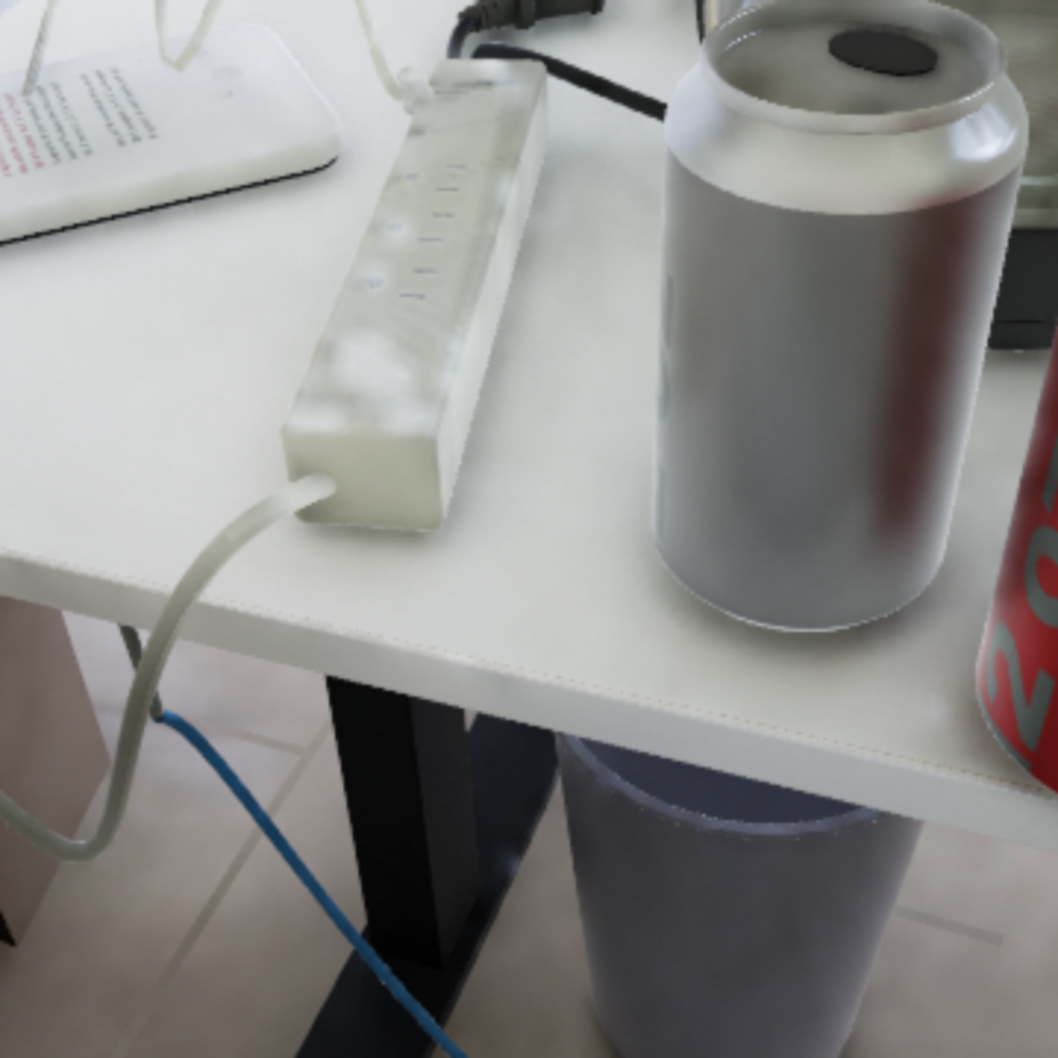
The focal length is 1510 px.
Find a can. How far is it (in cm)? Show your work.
Pixel: (765, 489)
Opposite edges: (658, 309), (990, 320)
Size in the image = sqrt((990 - 658)^2 + (320 - 309)^2) = 332 px
Actual size: about 6.3 cm
Distance from the camera = focal length * actual size / size in the image = 1510 * 6.3 / 332 = 28.7 cm
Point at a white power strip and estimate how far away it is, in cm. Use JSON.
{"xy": [483, 133], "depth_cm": 45.9}
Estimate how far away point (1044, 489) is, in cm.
26.3
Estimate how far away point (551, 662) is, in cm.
33.4
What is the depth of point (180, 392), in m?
0.422
